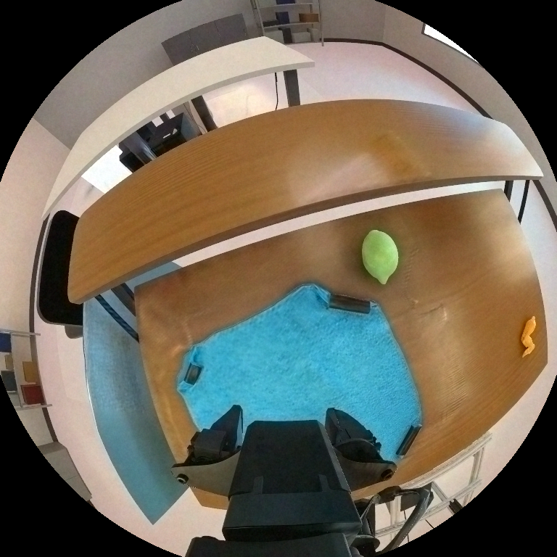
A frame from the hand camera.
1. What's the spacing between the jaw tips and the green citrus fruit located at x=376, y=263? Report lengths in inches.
Approximately 6.9 inches
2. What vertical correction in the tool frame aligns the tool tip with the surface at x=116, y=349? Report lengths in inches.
Down: 0.7 inches
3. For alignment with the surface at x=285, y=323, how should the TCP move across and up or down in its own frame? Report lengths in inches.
Right: 0.2 inches, up: 2.4 inches
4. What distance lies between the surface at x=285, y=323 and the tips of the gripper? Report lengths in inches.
Approximately 5.0 inches
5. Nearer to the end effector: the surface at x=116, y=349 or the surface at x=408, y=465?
The surface at x=408, y=465
